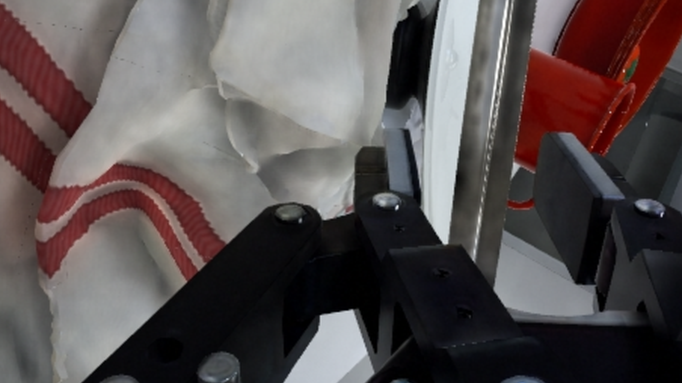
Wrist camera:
Input: How far are the tips of the gripper jaws from the point at [103, 216] (m)?
Output: 0.107 meters.
